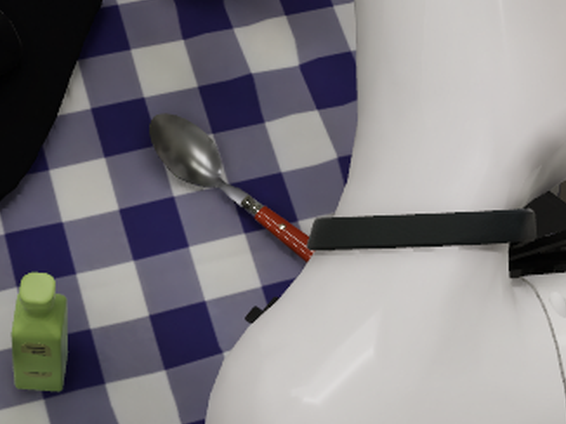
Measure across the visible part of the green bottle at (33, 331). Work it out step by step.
True size ≈ 3.7 cm
Edge pixels: (10, 331), (67, 331)
Size in the image = 67 - 10 = 57 px
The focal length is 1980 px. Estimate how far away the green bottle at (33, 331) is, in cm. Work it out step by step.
Distance from the camera = focal length * true size / size in the image = 1980 * 3.7 / 57 = 128.5 cm
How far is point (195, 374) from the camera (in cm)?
134.2
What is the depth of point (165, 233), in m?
1.401
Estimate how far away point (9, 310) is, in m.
1.352
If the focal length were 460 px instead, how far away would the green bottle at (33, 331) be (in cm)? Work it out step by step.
Distance from the camera = focal length * true size / size in the image = 460 * 3.7 / 57 = 29.9 cm
